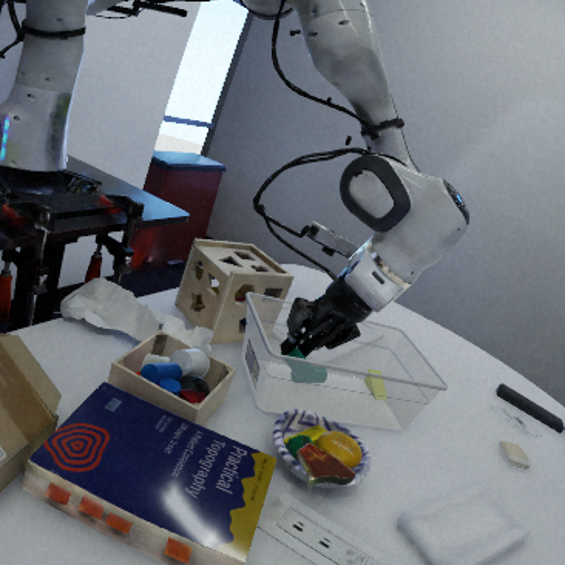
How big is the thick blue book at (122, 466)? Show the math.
Actual size ≈ 24.1 cm
Edge pixels: (50, 435), (256, 526)
Apparent size = sqrt((256 - 50)^2 + (526 - 435)^2) = 225 px
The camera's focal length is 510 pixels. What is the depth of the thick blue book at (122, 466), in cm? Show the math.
Depth = focal length * actual size / apparent size = 510 * 24.1 / 225 = 54.6 cm
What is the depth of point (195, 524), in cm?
49.0
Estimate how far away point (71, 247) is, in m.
2.209
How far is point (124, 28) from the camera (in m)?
1.745
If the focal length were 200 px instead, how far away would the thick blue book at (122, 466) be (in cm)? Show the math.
Depth = focal length * actual size / apparent size = 200 * 24.1 / 225 = 21.4 cm
